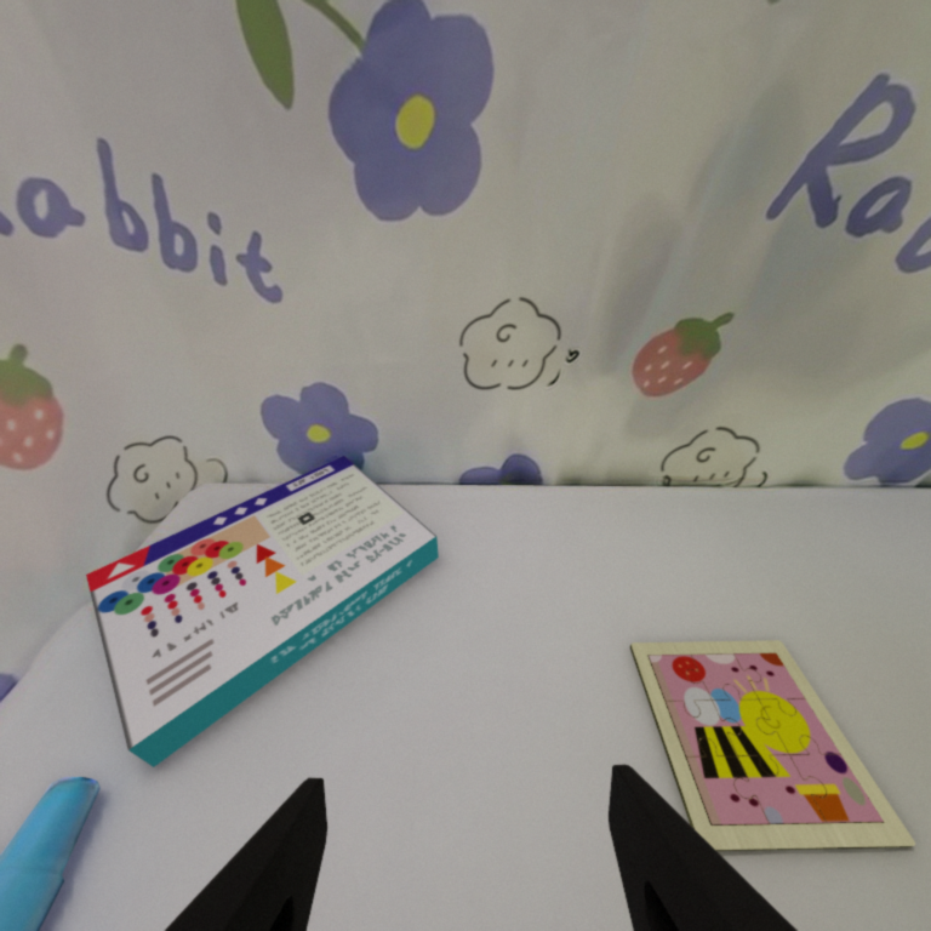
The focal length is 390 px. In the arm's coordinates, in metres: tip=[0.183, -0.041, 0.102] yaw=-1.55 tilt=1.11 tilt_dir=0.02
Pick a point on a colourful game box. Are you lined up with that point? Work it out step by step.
Colourful game box: pixel (160, 646)
Going straight down, the gripper lands at: (469, 905)
Error right in the picture: about -0.201 m
Error up in the picture: about 0.110 m
Picture right, in the arm's axes = (cos(yaw), sin(yaw)) = (cos(-1.55), sin(-1.55)) = (0.021, -1.000)
Picture up, in the arm's axes = (-sin(yaw), cos(yaw)) = (1.000, 0.021)
Move = error right * picture right + error up * picture up = -0.201 * (0.021, -1.000) + 0.110 * (1.000, 0.021) = (0.106, 0.203) m
Goal = tip + move = (0.183, -0.041) + (0.106, 0.203) = (0.289, 0.162) m
Distance to move = sqrt(0.106^2 + 0.203^2) = 0.229 m
Lined up (within 0.02 m)? 0.229 >= 0.02, so no
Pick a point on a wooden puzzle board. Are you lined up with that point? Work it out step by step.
Wooden puzzle board: pixel (838, 837)
Going straight down, the gripper lands at: (469, 905)
Error right in the picture: about 0.187 m
Error up in the picture: about 0.022 m
Picture right, in the arm's axes = (cos(yaw), sin(yaw)) = (cos(-1.55), sin(-1.55)) = (0.021, -1.000)
Picture up, in the arm's axes = (-sin(yaw), cos(yaw)) = (1.000, 0.021)
Move = error right * picture right + error up * picture up = 0.187 * (0.021, -1.000) + 0.022 * (1.000, 0.021) = (0.026, -0.187) m
Goal = tip + move = (0.183, -0.041) + (0.026, -0.187) = (0.209, -0.228) m
Distance to move = sqrt(0.026^2 + (-0.187)^2) = 0.189 m
Lined up (within 0.02 m)? 0.189 >= 0.02, so no
